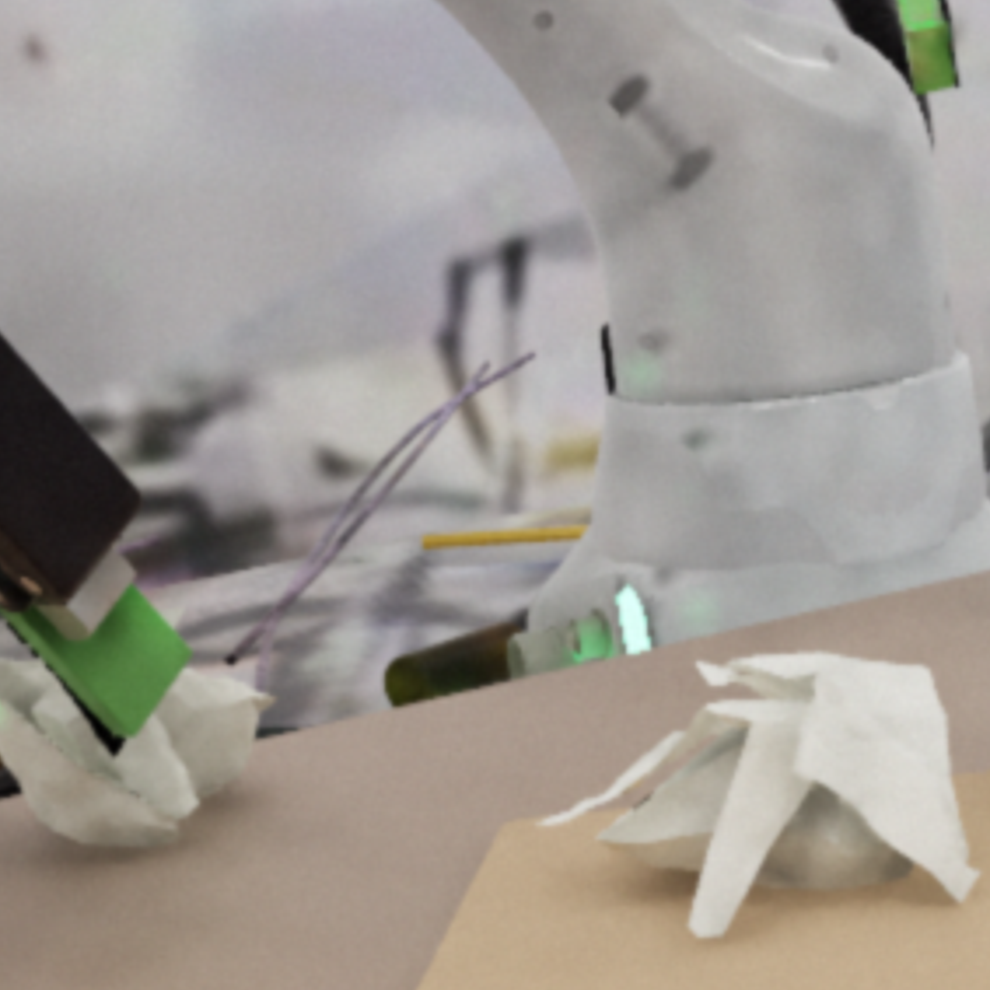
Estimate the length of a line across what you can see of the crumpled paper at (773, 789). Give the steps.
Real span ≈ 7.6 cm
Opposite edges: (539, 822), (947, 765)
Span in pixels = √((947 - 539)² + (822 - 765)²) = 412 px
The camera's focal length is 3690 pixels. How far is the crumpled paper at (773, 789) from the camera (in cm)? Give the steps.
Distance from the camera = focal length × real span / span in pixels = 3690 × 7.6 / 412 = 68.1 cm
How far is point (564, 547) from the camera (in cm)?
204.6
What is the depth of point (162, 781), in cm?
77.3
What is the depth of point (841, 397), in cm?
113.6
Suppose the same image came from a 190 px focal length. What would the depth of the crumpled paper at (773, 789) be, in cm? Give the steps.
Distance from the camera = focal length × real span / span in pixels = 190 × 7.6 / 412 = 3.5 cm
